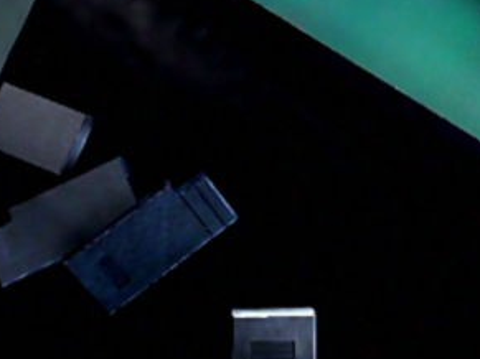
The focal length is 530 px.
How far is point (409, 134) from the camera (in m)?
0.145
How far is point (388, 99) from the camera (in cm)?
14.0
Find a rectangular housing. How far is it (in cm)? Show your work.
Pixel: (127, 259)
Edges: (84, 287), (215, 189)
Size in pixels = √((215 − 84)² + (287 − 189)²) = 164 px
Actual size ≈ 4.2 cm
Depth = focal length × actual size ÷ size in pixels = 530 × 4.2 ÷ 164 = 13.6 cm
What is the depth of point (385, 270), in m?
0.142
